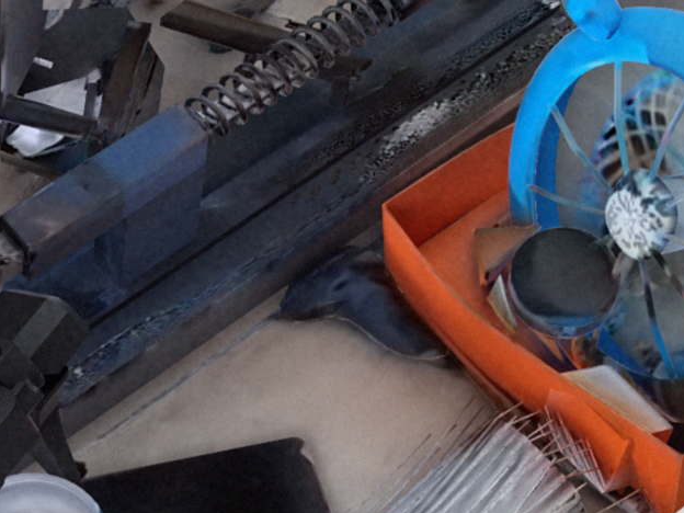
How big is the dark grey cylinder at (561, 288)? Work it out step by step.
Actual size ≈ 6.7 cm
Opposite edges: (546, 335), (581, 229)
Apparent size = √((581 − 546)² + (335 − 229)²) = 112 px
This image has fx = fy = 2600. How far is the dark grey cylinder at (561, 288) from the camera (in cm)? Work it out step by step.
Depth = focal length × actual size / apparent size = 2600 × 6.7 / 112 = 155.5 cm
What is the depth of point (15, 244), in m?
1.445
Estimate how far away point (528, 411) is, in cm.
157.3
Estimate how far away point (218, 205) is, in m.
1.595
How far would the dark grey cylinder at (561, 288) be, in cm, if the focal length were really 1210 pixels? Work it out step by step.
Depth = focal length × actual size / apparent size = 1210 × 6.7 / 112 = 72.4 cm
